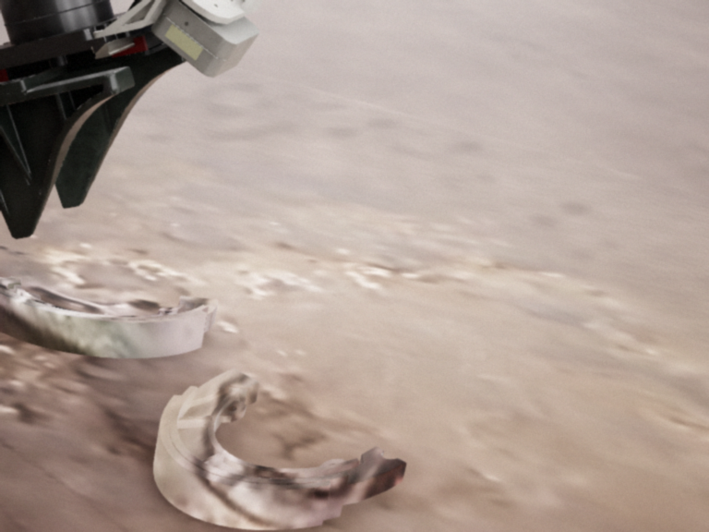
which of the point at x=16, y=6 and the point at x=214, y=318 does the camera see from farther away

The point at x=214, y=318.

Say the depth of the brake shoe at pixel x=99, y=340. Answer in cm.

83.3 cm.

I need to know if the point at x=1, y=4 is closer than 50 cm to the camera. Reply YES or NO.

NO.

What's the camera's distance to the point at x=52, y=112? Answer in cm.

75.0 cm.

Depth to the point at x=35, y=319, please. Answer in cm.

83.0 cm.

